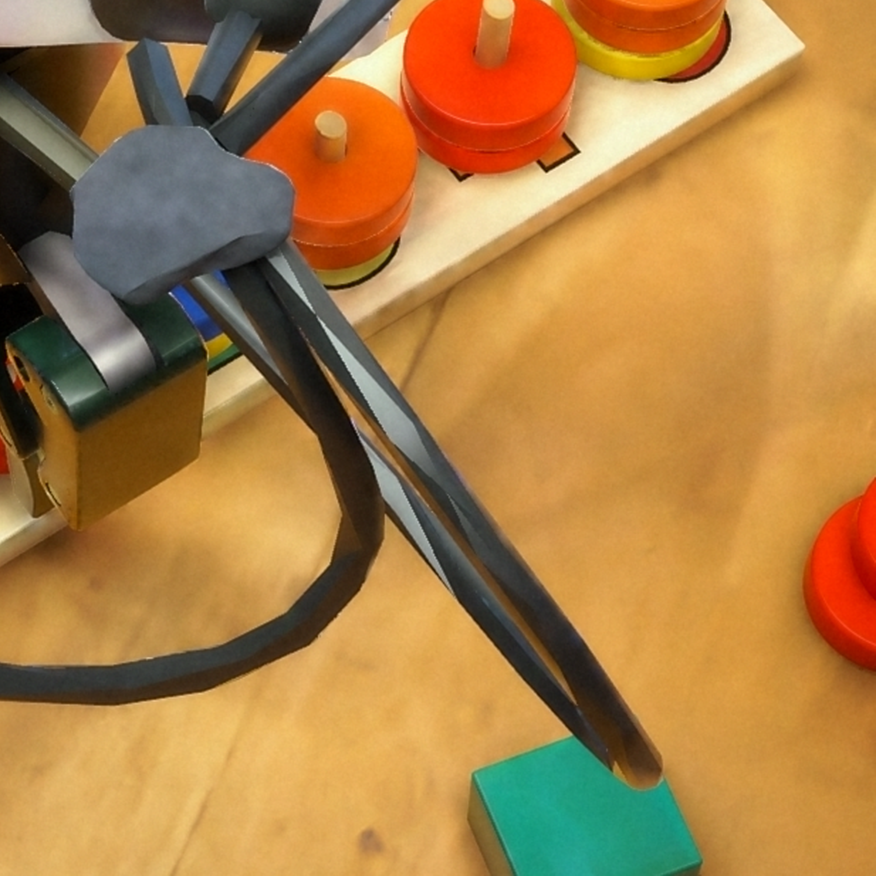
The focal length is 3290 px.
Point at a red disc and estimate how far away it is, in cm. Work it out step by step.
Position in the image: (538, 80)
Edge pixels: (401, 67), (576, 67)
Size in pixels = 576 - 401 = 175 px
True size: about 3.6 cm
Distance from the camera = focal length * true size / size in pixels = 3290 * 3.6 / 175 = 67.7 cm
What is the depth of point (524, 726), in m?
0.648
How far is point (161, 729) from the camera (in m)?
0.650
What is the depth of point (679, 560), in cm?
66.4
